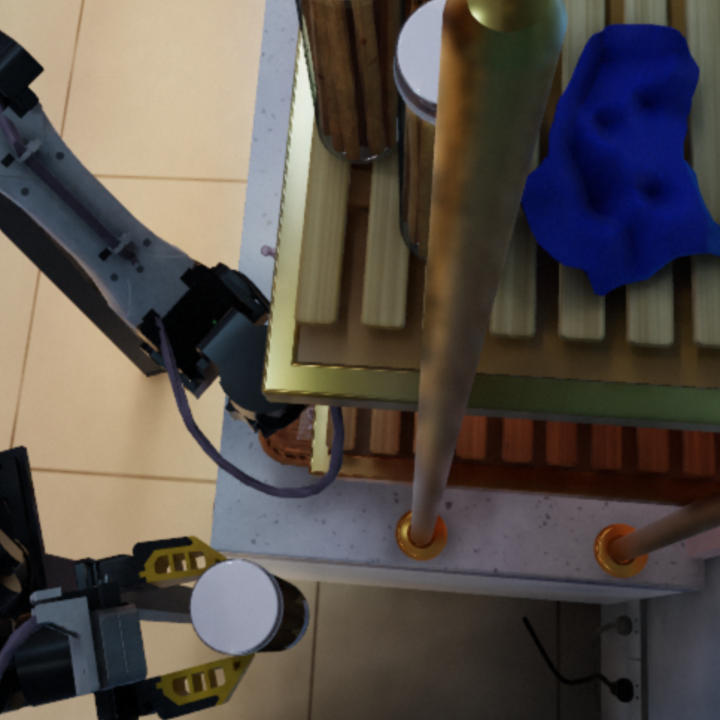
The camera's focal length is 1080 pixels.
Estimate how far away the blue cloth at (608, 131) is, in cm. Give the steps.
True span ≈ 14.8 cm
Endpoints: (589, 39), (639, 281)
Span in pixels = √((639 - 589)² + (281 - 39)²) = 247 px
Depth = focal length × true span / span in pixels = 1080 × 14.8 / 247 = 64.7 cm
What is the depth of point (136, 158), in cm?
222.3
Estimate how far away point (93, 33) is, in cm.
233.3
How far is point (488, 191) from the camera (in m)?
0.272
